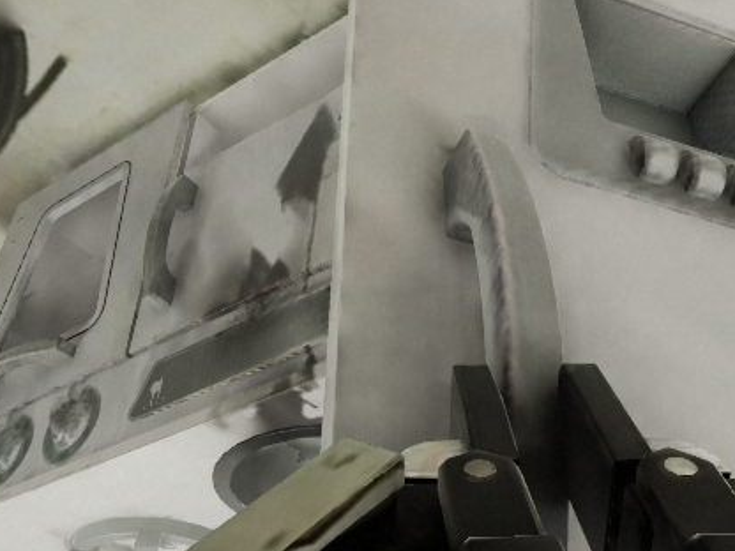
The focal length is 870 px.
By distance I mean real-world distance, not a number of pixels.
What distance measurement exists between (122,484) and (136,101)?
47.3cm

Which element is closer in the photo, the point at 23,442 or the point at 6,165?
the point at 23,442

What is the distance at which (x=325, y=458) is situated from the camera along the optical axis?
0.119 m

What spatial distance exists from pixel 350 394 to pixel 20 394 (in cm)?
59.4

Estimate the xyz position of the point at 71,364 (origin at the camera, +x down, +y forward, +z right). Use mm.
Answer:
(69, 684, -230)

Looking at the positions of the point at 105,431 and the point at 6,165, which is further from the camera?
the point at 6,165

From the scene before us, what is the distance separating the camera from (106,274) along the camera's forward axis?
0.733 metres

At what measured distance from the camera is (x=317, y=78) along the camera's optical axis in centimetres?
79.6

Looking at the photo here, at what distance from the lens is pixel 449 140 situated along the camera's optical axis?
0.825 ft

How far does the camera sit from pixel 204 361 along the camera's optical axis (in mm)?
582

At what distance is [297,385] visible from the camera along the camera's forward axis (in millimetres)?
502

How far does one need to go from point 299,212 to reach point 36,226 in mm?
394

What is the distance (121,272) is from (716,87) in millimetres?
503

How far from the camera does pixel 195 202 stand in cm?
71.1

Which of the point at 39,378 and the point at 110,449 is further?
the point at 39,378

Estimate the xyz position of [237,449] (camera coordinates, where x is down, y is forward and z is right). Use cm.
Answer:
(11.1, 55.6, -8.2)

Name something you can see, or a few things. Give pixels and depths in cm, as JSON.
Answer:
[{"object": "toy kitchen", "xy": [39, 325], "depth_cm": 77.8}]

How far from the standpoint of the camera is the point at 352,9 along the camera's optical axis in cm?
28.3
